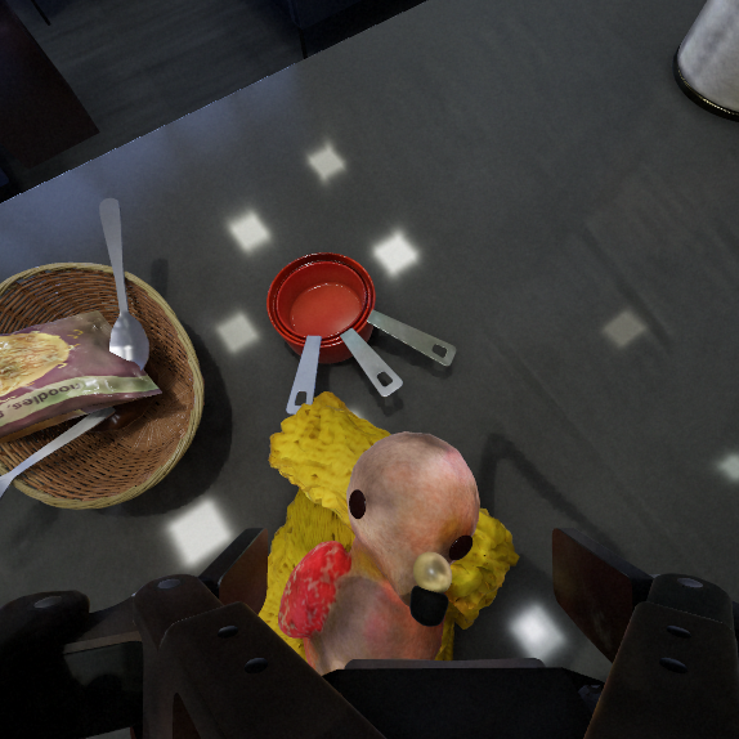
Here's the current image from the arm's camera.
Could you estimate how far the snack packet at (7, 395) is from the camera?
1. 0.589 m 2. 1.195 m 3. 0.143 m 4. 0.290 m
4
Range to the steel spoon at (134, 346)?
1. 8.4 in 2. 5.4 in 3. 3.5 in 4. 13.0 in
4
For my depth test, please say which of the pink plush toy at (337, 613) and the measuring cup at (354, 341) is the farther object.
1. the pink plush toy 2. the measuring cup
2
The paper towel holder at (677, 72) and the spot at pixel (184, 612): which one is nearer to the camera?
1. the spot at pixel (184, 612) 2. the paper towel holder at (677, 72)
1
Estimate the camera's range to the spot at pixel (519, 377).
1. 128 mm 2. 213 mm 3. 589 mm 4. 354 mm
4
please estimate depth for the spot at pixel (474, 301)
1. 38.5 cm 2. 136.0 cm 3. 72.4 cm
1
